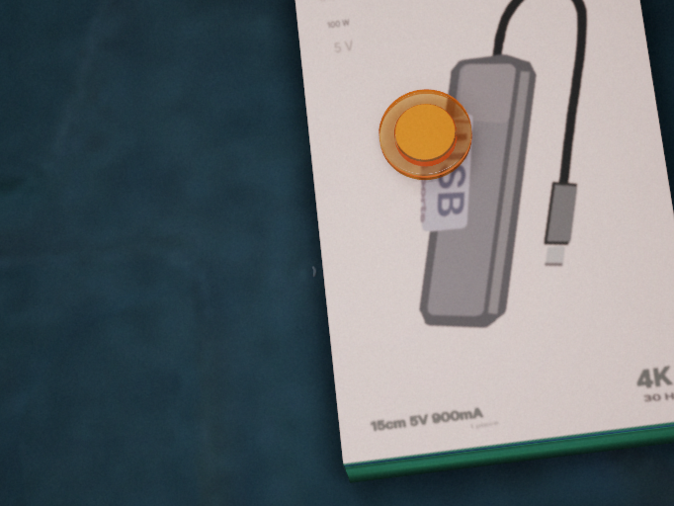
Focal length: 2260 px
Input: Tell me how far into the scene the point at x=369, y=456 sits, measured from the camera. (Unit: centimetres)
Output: ~68.7 cm
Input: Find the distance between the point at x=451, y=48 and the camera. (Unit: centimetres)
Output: ~72.7 cm
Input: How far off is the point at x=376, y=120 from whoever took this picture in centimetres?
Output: ~72.1 cm
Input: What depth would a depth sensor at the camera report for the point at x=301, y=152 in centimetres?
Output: ~74.5 cm
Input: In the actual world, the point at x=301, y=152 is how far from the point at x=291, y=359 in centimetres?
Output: ~7.1 cm
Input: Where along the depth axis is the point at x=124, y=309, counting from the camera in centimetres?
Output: ~73.3 cm
